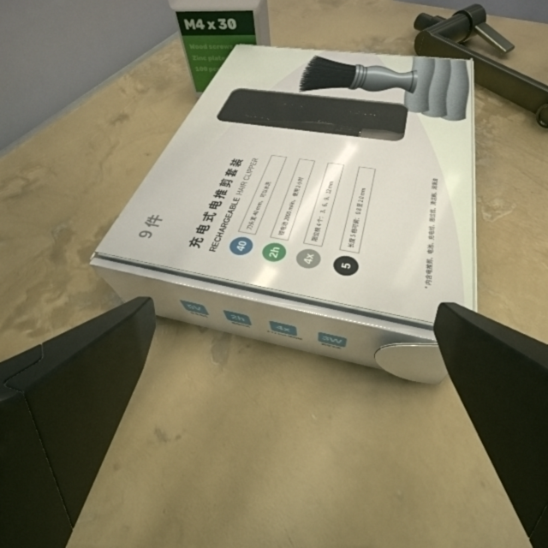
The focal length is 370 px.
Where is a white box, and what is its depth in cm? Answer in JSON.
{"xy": [221, 233], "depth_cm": 22.5}
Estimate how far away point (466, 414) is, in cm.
21.6
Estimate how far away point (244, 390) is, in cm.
23.2
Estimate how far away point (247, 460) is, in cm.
21.0
